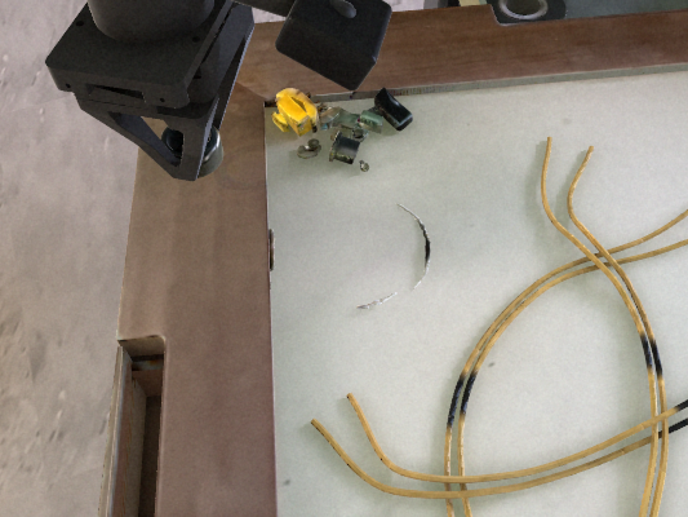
[request] how far away is the bent yellow wires at [402, 473] from the camera in this shot
(Unit: cm) No need to be exact. Spell it out.
[reply] Thirty-three centimetres
[request] Please estimate how far the curved black rectangular cap at [402, 118] lies from the bent yellow wires at [402, 473]. (Unit: cm) No need to be exact. Spell it out.
[reply] Twenty-five centimetres
[request] distance from camera to the curved black rectangular cap at [402, 118], in cm? No need to be exact. Spell it out.
[reply] Forty-seven centimetres
